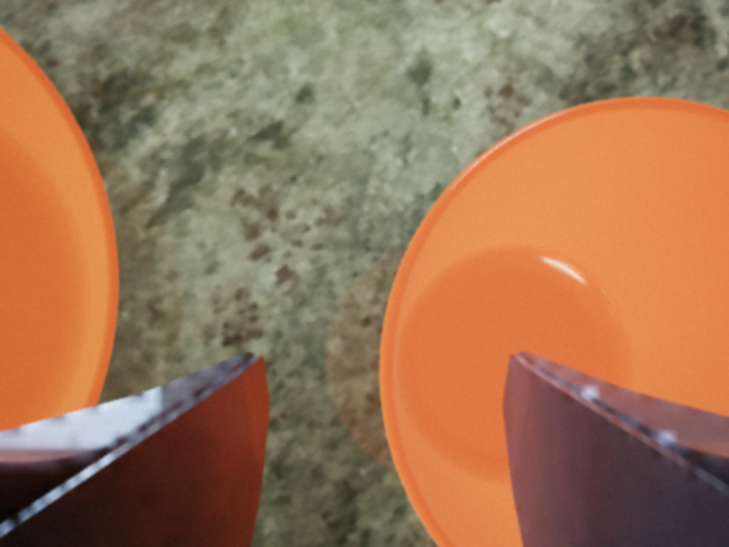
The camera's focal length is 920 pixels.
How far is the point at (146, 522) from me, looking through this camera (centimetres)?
7 centimetres

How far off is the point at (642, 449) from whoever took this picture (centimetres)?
7 centimetres

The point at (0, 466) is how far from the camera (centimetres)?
5 centimetres

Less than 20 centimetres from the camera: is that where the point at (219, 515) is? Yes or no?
yes

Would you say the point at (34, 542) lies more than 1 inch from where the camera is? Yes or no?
yes

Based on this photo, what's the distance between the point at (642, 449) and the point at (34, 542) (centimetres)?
4 centimetres

